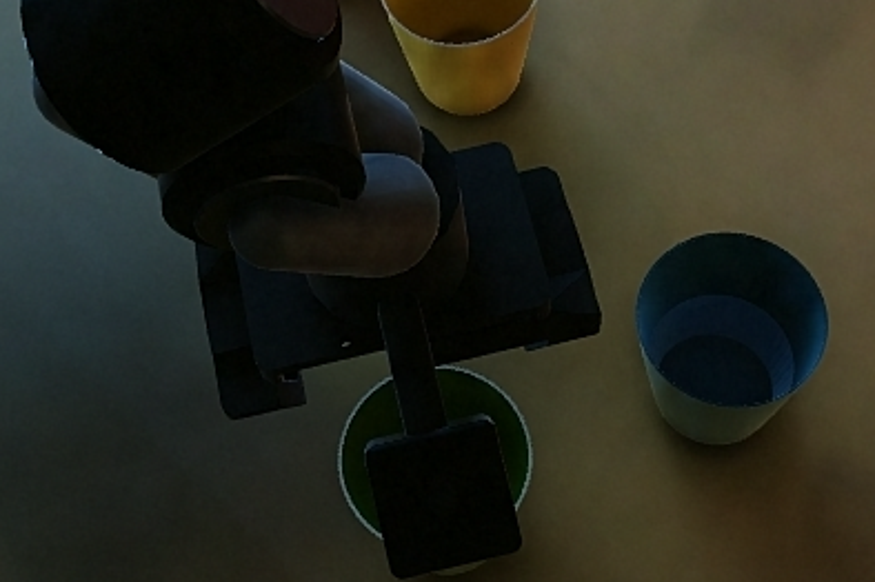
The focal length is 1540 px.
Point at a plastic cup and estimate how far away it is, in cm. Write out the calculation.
Location: (740, 363)
Opposite edges: (655, 398), (795, 258)
Span in the image = √((795 − 655)² + (398 − 258)²) = 198 px
True span ≈ 8.5 cm
Distance = focal length × true span ÷ span in the image = 1540 × 8.5 ÷ 198 = 66.1 cm
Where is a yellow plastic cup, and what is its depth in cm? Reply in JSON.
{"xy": [456, 49], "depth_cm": 71.4}
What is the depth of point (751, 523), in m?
0.677
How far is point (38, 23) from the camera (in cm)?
37.3
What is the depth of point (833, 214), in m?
0.745
